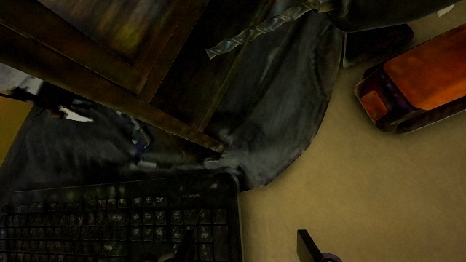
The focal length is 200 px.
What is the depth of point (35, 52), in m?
0.079
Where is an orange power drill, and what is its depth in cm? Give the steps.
Pixel: (437, 77)
Opposite edges: (423, 43), (451, 101)
Apparent size = √((451 - 423)² + (101 - 43)²) = 64 px
Physical size ≈ 5.9 cm
Depth = focal length × physical size / apparent size = 200 × 5.9 / 64 = 18.4 cm
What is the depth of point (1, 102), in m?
1.025
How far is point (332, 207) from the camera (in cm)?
22.5
